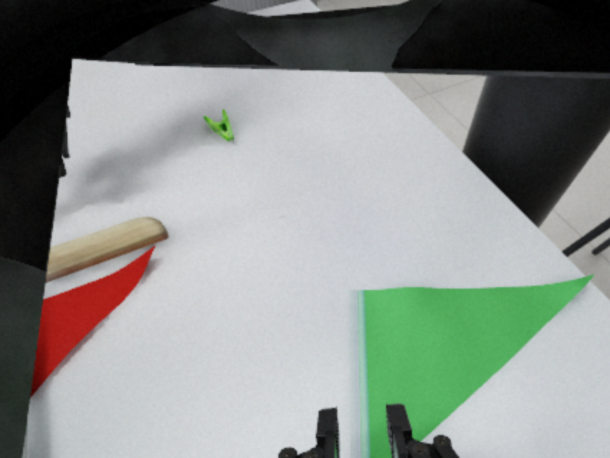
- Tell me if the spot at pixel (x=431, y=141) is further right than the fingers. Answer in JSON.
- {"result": true}
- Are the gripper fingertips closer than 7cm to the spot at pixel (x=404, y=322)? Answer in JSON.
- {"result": false}
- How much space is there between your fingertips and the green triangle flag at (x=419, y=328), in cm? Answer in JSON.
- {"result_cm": 10.6}
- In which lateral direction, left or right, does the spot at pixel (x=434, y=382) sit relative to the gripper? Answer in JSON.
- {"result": "right"}
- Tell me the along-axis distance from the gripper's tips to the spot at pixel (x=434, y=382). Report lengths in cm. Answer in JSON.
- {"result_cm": 6.4}
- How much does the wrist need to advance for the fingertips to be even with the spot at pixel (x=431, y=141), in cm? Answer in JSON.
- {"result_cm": 25.3}
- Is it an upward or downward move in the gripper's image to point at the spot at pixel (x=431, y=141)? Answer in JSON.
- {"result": "up"}
